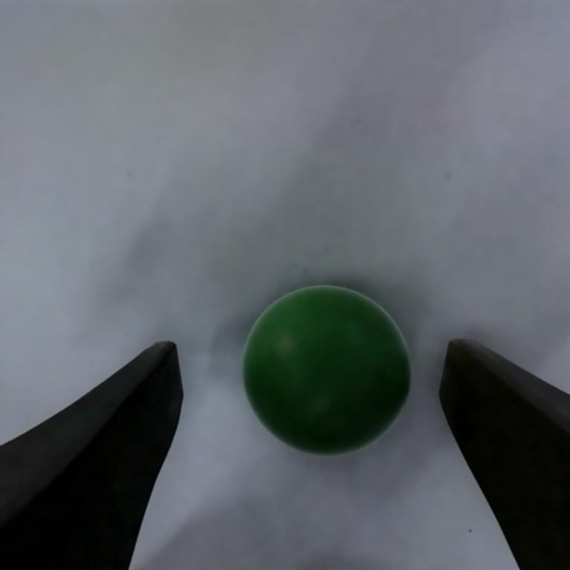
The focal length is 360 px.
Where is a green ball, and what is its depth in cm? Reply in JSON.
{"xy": [325, 367], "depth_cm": 7.6}
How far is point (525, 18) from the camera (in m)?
0.10
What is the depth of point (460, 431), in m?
0.09
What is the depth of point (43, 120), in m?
0.11
